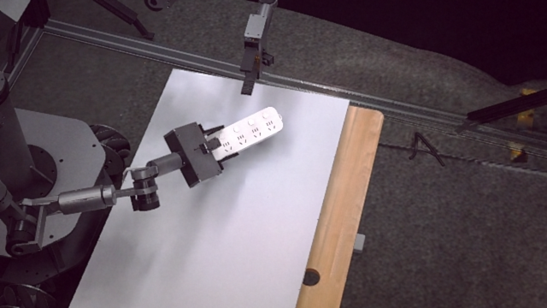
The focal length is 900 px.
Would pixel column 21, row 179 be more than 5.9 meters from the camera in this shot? no
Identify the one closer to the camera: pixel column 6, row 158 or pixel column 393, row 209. pixel column 6, row 158
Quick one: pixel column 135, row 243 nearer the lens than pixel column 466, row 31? yes
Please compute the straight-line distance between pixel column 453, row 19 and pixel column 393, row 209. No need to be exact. around 0.8 meters
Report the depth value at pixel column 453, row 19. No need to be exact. around 3.3 meters
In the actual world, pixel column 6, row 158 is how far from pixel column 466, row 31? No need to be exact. around 1.8 meters
